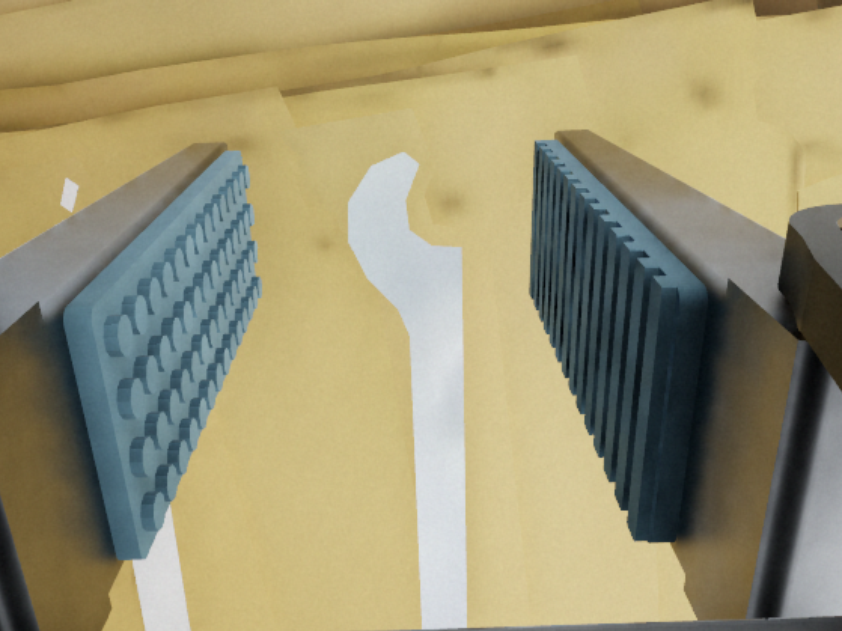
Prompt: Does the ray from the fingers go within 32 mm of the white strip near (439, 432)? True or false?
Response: False.

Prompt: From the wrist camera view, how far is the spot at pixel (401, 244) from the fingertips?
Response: About 52 mm.

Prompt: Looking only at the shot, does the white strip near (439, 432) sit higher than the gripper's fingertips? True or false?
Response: False.

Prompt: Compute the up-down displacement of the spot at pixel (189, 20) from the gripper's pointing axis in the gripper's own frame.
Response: 24 mm up in the wrist view.

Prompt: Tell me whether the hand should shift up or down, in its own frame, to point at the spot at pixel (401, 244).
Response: In the gripper frame, the vertical direction toward the spot at pixel (401, 244) is down.

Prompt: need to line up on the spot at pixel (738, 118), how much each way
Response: 67 mm to the right and 7 mm up, roughly.

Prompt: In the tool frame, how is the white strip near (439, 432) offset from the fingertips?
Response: In the gripper frame, the offset from the fingertips to the white strip near (439, 432) is 10 mm to the right, 61 mm down and 47 mm forward.

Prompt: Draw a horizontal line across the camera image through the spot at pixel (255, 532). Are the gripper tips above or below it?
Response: In the camera image, the gripper tips are above the spot at pixel (255, 532).

